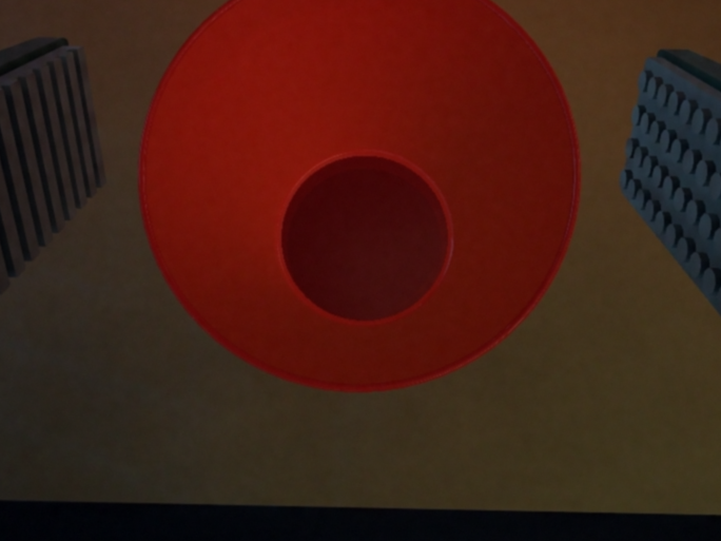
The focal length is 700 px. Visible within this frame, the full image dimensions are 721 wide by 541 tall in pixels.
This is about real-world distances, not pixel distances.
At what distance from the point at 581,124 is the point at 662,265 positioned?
55 mm

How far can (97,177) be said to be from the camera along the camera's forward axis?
0.112m

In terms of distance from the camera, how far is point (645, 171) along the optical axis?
101mm

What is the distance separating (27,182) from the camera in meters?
0.090

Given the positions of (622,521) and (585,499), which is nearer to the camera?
(622,521)

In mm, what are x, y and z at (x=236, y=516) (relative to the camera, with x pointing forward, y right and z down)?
(26, -5, 9)

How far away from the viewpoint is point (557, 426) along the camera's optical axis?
8.99 inches

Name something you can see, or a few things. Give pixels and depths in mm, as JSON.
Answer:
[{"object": "orange red plastic cup", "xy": [355, 204], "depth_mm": 203}]

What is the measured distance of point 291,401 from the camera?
0.231 m

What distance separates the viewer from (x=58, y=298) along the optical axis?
0.236 meters

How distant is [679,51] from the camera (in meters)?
0.102

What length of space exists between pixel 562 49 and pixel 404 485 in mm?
157

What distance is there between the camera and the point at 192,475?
229 millimetres

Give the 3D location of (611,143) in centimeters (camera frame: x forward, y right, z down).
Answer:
(23.8, 8.6, -4.3)

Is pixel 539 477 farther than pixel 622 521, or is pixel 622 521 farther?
pixel 539 477

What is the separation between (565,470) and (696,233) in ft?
0.519

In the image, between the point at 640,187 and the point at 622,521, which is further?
the point at 640,187

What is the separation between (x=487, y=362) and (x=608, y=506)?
0.195ft
